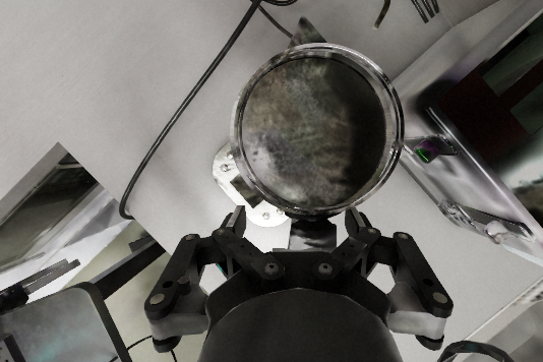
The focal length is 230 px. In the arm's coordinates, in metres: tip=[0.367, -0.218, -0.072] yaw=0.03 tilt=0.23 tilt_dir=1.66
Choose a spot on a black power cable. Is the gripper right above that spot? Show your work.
Black power cable: at (127, 193)
Going straight down, the gripper lands at: (295, 205)
Gap right in the picture ≈ -0.275 m
Gap up in the picture ≈ -0.022 m, after correcting for the viewing angle (in raw pixels, the point is above the landing spot)
Picture right, in the arm's axes = (cos(yaw), sin(yaw)) = (cos(0.03), sin(0.03)) = (1.000, 0.030)
Picture up, in the arm's axes = (-sin(yaw), cos(yaw)) = (-0.030, 1.000)
Move = gap right × picture right + gap up × picture up = -0.275 × (1.000, 0.030) + (-0.022) × (-0.030, 1.000) = (-0.274, -0.030) m
Goal = tip + move = (0.367, -0.218) + (-0.274, -0.030) = (0.093, -0.248) m
Distance to move = √((-0.274)² + (-0.030)²) = 0.276 m
Lined up (within 0.02 m)? 0.276 ≥ 0.02, so no
